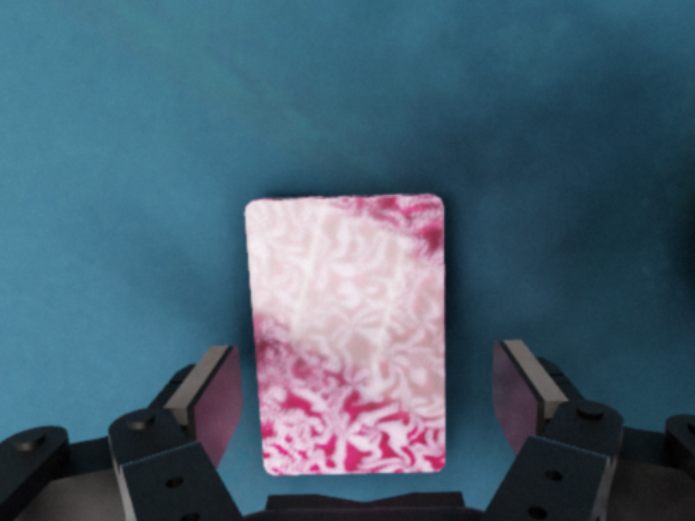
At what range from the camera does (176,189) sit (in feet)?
0.53

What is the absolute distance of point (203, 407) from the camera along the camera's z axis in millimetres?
118

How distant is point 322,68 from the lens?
0.497ft

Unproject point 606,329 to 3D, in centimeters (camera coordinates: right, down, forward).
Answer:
(8.4, 2.2, 16.5)

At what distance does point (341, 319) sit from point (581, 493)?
91mm

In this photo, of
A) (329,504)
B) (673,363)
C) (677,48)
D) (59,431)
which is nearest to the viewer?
(329,504)

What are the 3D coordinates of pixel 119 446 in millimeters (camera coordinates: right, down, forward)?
(-41, 34, 97)

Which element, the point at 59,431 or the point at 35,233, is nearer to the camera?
the point at 59,431

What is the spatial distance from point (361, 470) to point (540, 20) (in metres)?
0.15

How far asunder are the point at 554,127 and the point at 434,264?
2.17 inches

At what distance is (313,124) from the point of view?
15.5 centimetres

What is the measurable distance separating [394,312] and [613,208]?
75 mm

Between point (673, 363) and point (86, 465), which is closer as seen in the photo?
point (86, 465)

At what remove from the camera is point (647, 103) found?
0.488 ft

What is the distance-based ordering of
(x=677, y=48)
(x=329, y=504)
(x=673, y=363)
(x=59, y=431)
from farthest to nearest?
(x=673, y=363) > (x=677, y=48) > (x=59, y=431) > (x=329, y=504)

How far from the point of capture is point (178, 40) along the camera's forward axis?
0.498 ft

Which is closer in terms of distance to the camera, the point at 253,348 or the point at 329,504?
the point at 329,504

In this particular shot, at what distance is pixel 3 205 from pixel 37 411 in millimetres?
70

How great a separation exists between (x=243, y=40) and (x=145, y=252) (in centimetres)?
7.2

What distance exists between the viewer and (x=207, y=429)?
0.12 m

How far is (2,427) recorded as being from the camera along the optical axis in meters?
0.18

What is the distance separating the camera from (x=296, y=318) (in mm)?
156

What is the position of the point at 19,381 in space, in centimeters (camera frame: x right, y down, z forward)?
(-10.9, 4.0, 17.9)
